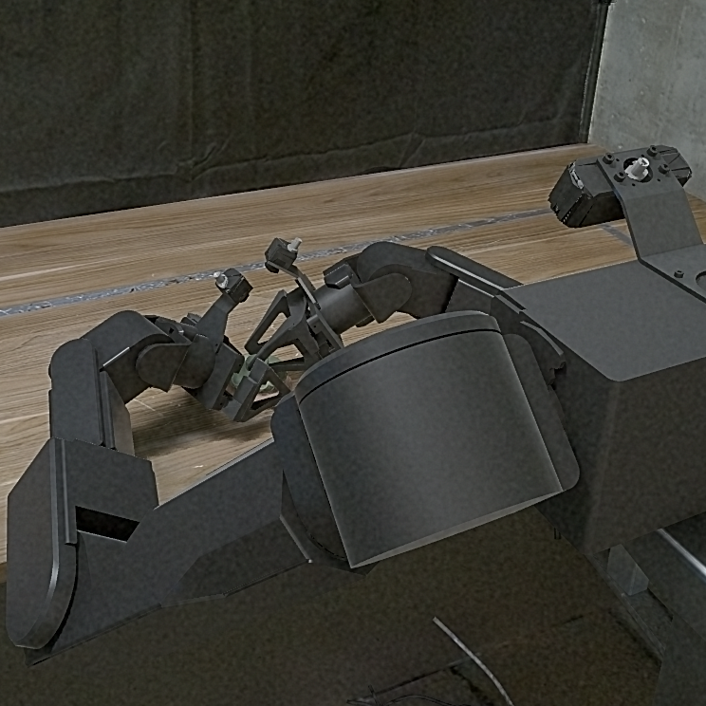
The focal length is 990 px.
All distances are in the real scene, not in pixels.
[INFO] the spot at pixel (x=334, y=39) to the spot at pixel (x=652, y=510) dist: 1.18 m
[INFO] the spot at pixel (x=638, y=135) depth: 1.79 m
[INFO] depth of the spot at pixel (x=197, y=89): 1.51 m
[INFO] the spot at pixel (x=652, y=510) depth value: 0.56 m
[INFO] viewer distance to the spot at pixel (x=11, y=492): 0.85 m
